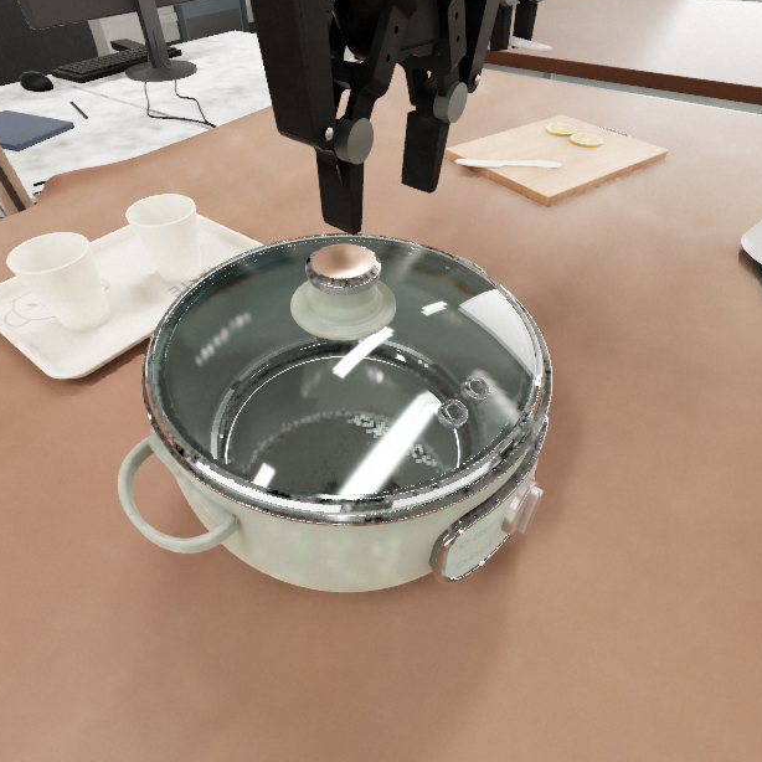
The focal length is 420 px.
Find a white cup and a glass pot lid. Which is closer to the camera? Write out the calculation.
White cup: pixel (178, 241), depth ≈ 49.0 cm
Glass pot lid: pixel (422, 396), depth ≈ 21.1 cm
Compare the depths: 21.1 < 49.0
Answer: glass pot lid
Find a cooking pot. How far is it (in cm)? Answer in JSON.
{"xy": [314, 557], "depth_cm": 21.5}
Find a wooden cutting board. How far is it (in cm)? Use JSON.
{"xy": [578, 171], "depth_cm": 71.4}
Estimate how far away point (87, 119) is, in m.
0.963
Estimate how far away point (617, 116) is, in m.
0.931
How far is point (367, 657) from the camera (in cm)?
27.7
